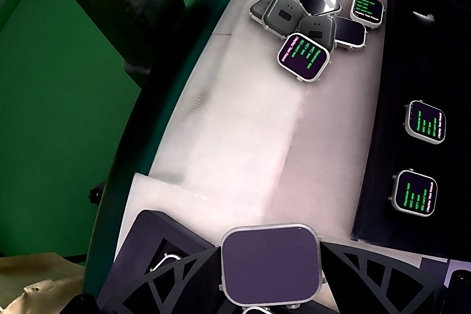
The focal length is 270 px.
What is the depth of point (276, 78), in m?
0.252
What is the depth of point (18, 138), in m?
1.023
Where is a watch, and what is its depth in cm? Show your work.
Pixel: (248, 261)
Edges: (221, 270), (321, 263)
Size in pixels = sqrt((321 - 221)**2 + (270 - 263)**2) = 100 px
Real size ~ 4.3 cm
Distance from the camera = focal length * real size / size in pixels = 270 * 4.3 / 100 = 11.6 cm
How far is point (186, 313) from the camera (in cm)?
7.0
